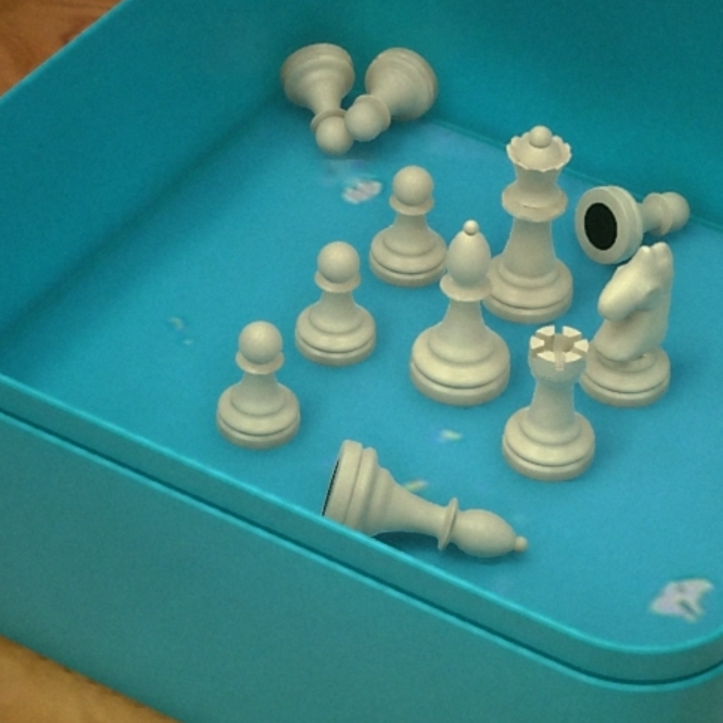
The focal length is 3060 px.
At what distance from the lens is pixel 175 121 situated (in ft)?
2.119

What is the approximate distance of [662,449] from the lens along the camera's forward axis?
23.53 inches

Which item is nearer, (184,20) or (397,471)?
(397,471)

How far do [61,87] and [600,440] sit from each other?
0.126 metres

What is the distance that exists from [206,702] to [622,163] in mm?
183

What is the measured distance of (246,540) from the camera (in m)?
0.504

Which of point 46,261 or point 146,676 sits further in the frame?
point 46,261

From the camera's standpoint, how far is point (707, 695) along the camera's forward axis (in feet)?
1.583

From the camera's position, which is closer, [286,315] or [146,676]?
[146,676]

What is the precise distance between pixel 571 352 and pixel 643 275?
0.028 meters

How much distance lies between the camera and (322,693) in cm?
51.4

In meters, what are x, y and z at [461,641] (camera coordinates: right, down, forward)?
(0.016, 0.045, 0.489)

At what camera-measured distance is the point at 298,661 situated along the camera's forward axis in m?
0.513

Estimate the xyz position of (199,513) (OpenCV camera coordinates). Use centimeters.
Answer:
(-2.7, 2.5, 50.7)

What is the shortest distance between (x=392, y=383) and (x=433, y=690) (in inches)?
4.79

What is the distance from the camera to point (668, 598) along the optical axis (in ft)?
1.854

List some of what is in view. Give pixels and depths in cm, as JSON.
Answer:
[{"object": "white chess pawn", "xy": [400, 248], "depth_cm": 63.1}]

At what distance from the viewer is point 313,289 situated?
2.074 ft
